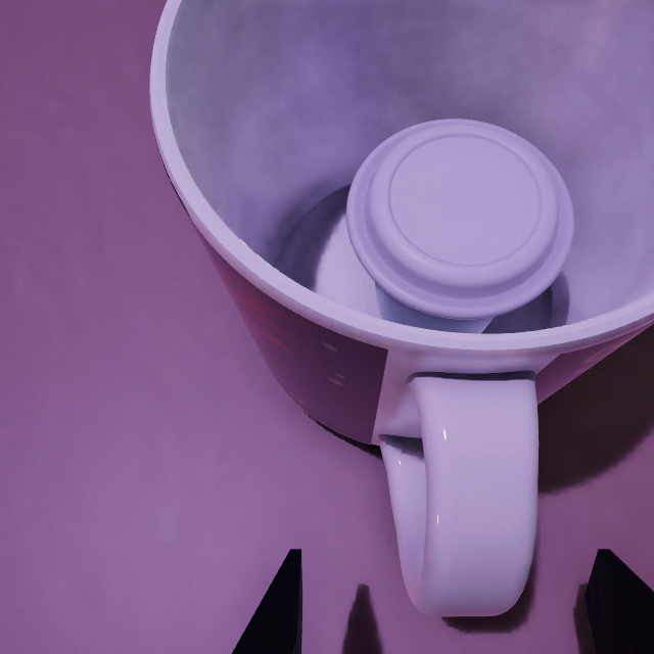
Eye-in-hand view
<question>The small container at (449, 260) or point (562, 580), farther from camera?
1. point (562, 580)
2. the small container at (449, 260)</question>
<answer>1.</answer>
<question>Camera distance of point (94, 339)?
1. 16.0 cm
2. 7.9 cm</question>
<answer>1.</answer>
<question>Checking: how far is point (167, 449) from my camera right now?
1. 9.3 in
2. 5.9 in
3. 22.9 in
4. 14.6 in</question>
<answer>2.</answer>
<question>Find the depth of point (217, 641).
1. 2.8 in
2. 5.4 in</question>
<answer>2.</answer>
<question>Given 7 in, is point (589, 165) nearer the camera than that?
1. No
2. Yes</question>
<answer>2.</answer>
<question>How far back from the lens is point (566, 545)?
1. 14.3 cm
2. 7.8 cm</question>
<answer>1.</answer>
